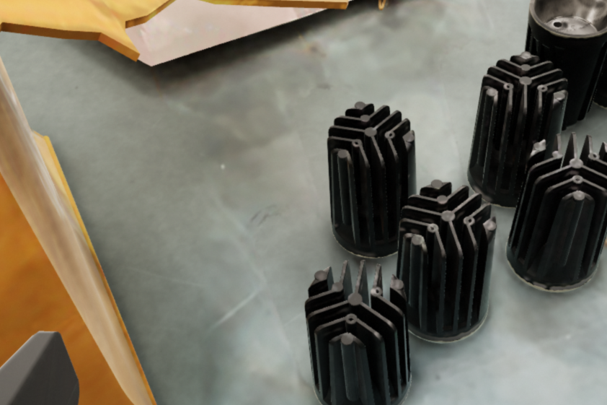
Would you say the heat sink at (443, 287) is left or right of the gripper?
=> Right.
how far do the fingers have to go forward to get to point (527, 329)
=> 187 mm forward.
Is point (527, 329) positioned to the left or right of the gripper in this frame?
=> Pretty sure it's right.
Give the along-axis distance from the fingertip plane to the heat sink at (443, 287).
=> Around 175 mm forward.
